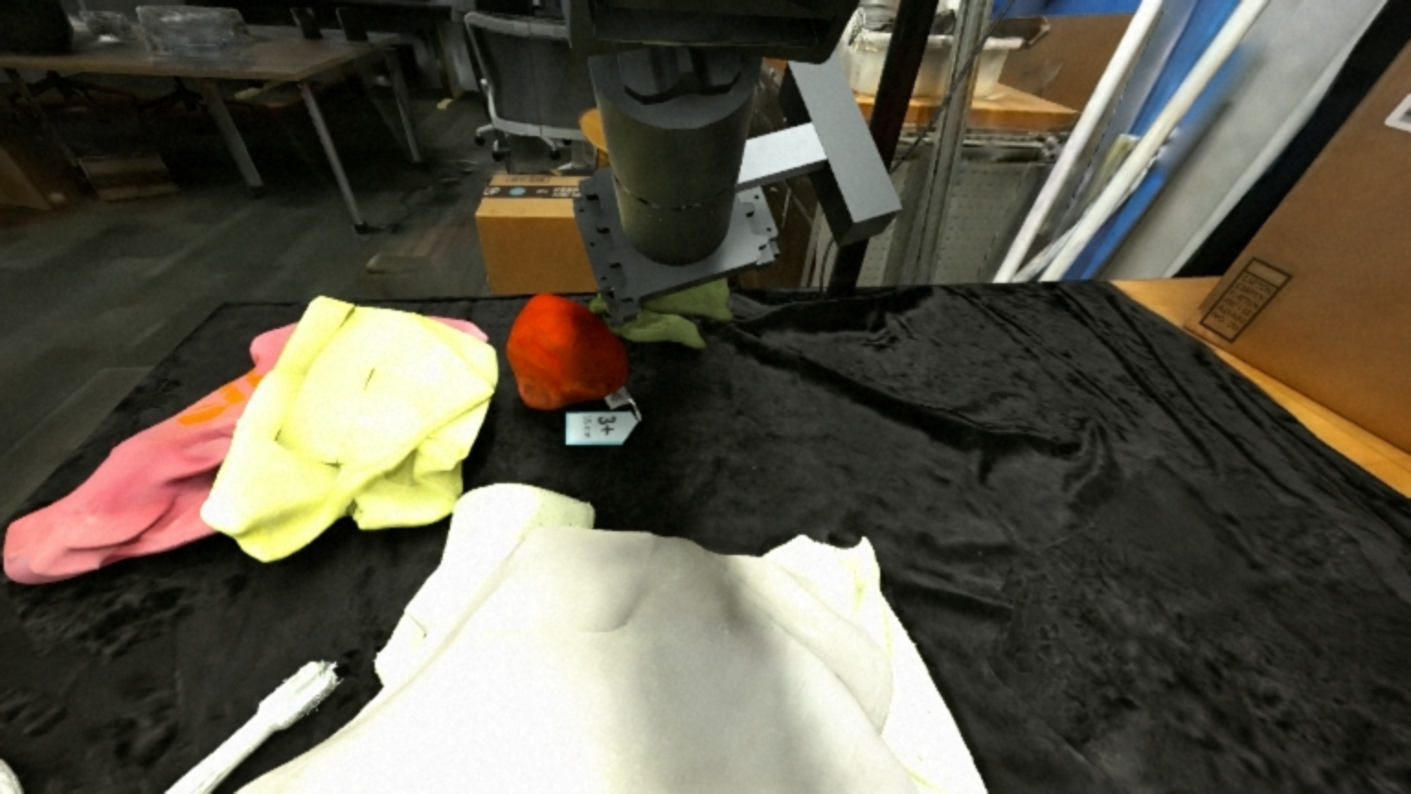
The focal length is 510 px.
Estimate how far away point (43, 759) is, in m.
0.21
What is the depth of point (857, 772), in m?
0.13
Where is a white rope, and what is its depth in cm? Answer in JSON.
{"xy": [304, 688], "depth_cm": 22.8}
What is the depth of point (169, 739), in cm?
22.2
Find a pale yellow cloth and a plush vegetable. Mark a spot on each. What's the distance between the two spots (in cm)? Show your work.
Pale yellow cloth: pixel (381, 440), depth ≈ 28.4 cm
Plush vegetable: pixel (548, 340), depth ≈ 31.7 cm
Gap across the image ≈ 10.2 cm
Depth gap = 31.7 − 28.4 = 3.3 cm
Straight-line distance = √(gap across the image² + depth gap²) = √(10.2² + 3.3²) = 10.7 cm
